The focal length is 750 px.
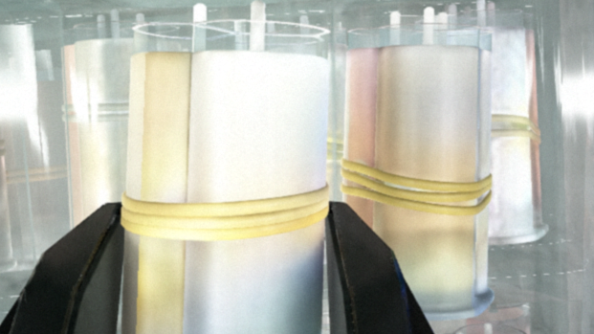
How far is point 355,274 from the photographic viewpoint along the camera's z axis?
10.9 cm

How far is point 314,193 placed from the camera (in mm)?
116

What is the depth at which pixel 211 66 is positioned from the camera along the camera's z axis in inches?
4.39

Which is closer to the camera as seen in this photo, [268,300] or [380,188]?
[268,300]

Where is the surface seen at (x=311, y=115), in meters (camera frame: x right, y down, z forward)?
(0.002, -0.008, 0.115)

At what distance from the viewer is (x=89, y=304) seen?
0.108 meters

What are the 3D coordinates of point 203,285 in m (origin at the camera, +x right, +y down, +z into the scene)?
(-0.014, 0.018, 0.113)

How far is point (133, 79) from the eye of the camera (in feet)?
0.397

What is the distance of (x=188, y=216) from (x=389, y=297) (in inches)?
1.27

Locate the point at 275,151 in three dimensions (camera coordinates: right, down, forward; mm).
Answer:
(-3, -2, 112)

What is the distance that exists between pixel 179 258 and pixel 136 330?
0.046ft

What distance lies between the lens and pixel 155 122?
0.117m

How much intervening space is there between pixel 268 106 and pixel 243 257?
23 mm

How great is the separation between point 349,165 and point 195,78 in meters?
0.069

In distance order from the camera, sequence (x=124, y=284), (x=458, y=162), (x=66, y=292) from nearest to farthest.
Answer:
1. (x=66, y=292)
2. (x=124, y=284)
3. (x=458, y=162)

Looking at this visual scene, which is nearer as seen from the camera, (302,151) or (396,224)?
(302,151)

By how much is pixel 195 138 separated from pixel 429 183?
0.213ft

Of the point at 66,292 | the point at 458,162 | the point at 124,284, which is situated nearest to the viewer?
the point at 66,292

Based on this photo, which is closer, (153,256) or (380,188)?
(153,256)

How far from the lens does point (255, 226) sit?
0.111 m

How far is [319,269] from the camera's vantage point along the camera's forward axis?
0.392ft

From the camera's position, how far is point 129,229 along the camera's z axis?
0.120 m

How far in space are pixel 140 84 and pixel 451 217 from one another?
0.077 meters
